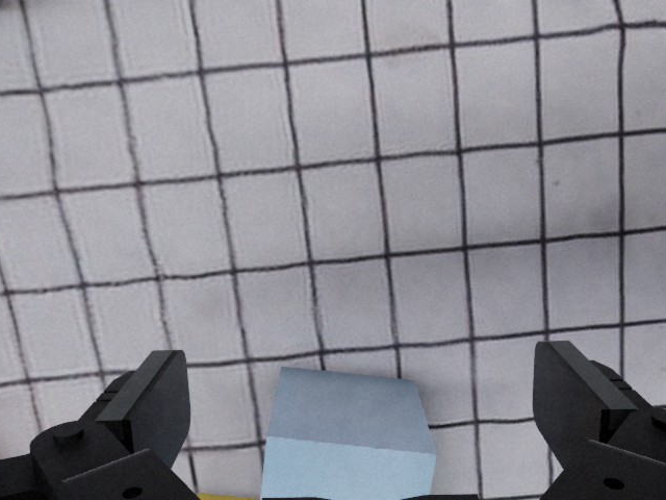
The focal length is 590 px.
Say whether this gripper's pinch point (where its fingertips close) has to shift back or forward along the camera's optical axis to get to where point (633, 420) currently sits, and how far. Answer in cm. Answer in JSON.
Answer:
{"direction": "back", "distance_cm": 5.1}

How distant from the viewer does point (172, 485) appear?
0.077 m

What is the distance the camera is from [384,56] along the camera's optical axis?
277 millimetres

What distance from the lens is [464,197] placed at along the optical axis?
290 millimetres

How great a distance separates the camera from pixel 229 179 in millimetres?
289

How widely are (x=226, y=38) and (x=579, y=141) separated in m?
0.175

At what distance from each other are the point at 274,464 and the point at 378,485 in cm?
4.4

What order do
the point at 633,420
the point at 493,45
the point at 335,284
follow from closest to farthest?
1. the point at 633,420
2. the point at 493,45
3. the point at 335,284

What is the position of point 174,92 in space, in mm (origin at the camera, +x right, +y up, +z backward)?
(-75, 74, -279)

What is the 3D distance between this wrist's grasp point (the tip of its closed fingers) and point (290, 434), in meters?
0.107

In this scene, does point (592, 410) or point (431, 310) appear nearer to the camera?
point (592, 410)

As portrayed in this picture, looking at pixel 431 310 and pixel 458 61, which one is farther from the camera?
pixel 431 310

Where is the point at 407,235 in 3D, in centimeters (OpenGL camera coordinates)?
(3.7, 0.7, -29.6)

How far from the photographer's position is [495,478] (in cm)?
32.5

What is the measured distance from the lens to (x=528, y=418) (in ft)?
1.036

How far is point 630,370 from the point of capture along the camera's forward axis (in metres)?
0.311

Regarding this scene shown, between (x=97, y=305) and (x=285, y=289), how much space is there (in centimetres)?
9.7

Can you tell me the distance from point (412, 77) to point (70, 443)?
0.749 ft

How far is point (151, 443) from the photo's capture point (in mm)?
118

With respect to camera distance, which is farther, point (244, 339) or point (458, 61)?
point (244, 339)

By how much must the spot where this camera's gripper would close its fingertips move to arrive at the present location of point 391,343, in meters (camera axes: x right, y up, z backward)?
(0.024, -0.017, -0.155)

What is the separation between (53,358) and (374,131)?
203 mm

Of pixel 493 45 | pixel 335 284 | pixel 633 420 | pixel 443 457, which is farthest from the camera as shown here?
pixel 443 457

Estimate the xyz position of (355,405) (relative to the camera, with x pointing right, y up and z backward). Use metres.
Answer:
(0.010, -0.073, -0.277)

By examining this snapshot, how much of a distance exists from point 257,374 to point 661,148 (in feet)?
0.757

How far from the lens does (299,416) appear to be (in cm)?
26.1

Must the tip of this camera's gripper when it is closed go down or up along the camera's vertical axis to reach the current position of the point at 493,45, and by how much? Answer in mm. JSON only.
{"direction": "up", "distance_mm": 127}
